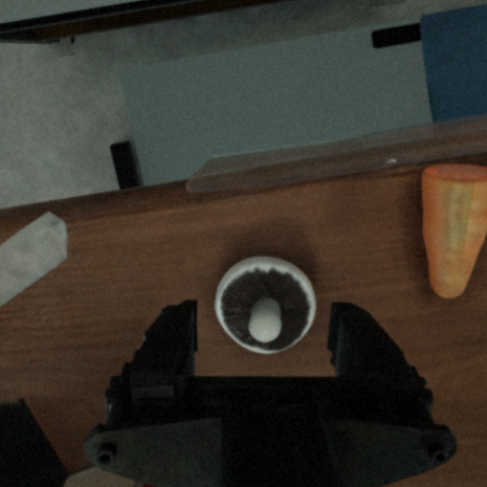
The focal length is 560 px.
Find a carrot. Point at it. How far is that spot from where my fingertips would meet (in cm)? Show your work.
Where the fingertips would meet: pixel (264, 325), depth ~ 21.3 cm
Carrot: pixel (470, 186), depth ~ 21.8 cm
Ahead = object depth - fingertip depth = 21.8 - 21.3 = 0.5 cm
Right of the fingertips ~ 8.1 cm
Down from the fingertips ~ -5.3 cm
Total distance = sqrt(ahead**2 + right**2 + down**2) = sqrt(0.5**2 + 8.1**2 + (-5.3)**2) = 9.7 cm
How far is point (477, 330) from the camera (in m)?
0.268
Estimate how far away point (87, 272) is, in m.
0.262
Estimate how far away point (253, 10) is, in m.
0.850
